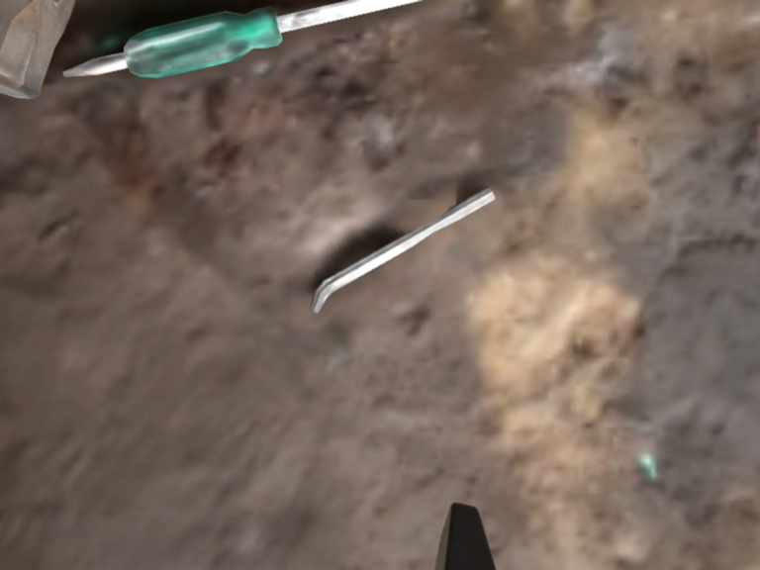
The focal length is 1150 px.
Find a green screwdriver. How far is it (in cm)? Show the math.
Pixel: (195, 48)
Edges: (236, 13), (245, 53)
Size in the image = √((245 - 236)² + (53 - 13)²) = 41 px
Actual size ≈ 1.6 cm
Depth = focal length × actual size / size in the image = 1150 × 1.6 / 41 = 44.9 cm
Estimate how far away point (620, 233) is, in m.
0.454
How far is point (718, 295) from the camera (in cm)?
45.1
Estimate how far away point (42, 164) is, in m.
0.458
